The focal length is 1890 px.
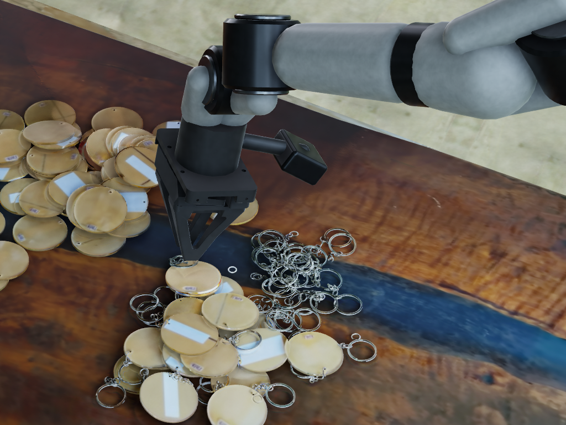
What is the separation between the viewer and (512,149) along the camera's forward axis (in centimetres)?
305.4

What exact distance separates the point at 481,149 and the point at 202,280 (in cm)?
140.3

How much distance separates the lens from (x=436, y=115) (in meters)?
3.107

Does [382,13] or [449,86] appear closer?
[449,86]

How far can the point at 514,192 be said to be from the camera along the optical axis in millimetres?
1838

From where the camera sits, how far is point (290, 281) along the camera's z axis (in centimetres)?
173.1

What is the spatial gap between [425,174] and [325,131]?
11.3 cm

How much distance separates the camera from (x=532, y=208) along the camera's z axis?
5.978ft

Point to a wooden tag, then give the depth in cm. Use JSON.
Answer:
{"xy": [101, 209], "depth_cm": 176.6}

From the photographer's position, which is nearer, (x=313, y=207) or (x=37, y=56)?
(x=313, y=207)

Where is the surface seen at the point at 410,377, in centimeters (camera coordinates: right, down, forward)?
(11.2, 14.4, 165.1)

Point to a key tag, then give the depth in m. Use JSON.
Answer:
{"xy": [276, 354], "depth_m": 1.650}

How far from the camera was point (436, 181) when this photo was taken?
1844mm

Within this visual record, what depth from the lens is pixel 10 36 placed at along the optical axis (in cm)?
197.9

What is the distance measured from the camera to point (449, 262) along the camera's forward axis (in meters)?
1.761

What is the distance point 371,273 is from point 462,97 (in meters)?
0.393

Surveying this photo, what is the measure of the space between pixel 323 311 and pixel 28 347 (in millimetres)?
265

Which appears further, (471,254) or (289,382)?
(471,254)

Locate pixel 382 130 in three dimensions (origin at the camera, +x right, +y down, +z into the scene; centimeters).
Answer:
(12.3, -10.1, 233.1)
